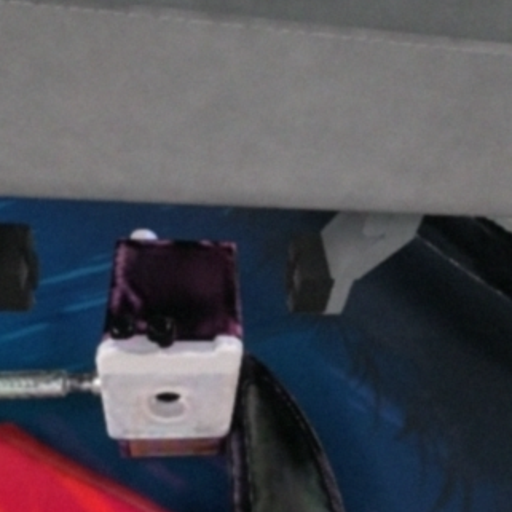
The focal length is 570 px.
To grasp the dark purple box, what opening width is needed in m?
0.043 m
depth from camera for the dark purple box
Measure in m.
0.183 m
